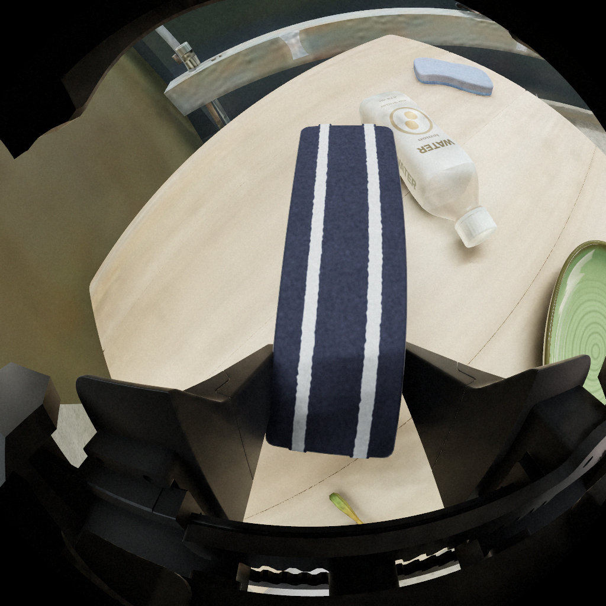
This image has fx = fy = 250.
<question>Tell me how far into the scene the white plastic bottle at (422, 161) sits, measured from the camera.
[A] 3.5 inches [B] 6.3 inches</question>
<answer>B</answer>
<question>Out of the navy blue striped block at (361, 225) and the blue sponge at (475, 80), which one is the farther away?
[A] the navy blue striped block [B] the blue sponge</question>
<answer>B</answer>
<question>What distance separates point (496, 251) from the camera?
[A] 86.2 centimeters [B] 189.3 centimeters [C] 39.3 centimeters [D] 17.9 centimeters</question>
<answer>D</answer>
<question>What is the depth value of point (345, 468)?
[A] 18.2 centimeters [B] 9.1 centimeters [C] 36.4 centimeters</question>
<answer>A</answer>
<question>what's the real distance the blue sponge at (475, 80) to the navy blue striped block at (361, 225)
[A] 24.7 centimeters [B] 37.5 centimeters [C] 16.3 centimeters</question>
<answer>B</answer>
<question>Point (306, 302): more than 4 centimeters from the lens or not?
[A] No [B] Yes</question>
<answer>B</answer>
